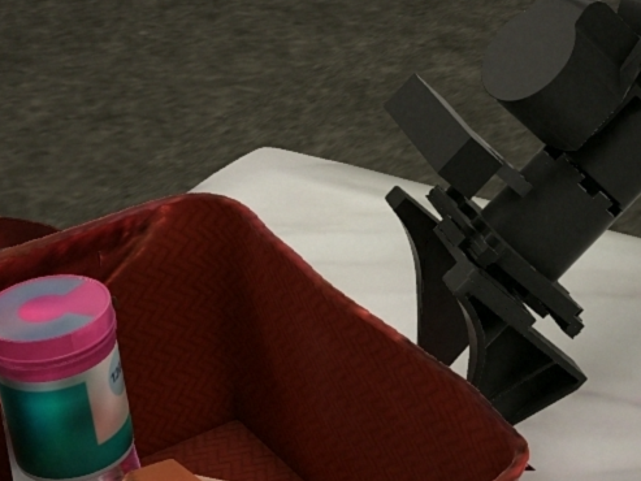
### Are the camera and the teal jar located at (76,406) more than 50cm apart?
Yes.

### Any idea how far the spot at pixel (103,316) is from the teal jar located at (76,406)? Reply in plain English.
Around 5.1cm, point to point.

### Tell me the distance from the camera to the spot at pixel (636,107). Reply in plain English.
86.9cm, roughly.

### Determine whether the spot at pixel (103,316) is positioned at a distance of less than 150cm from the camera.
Yes.

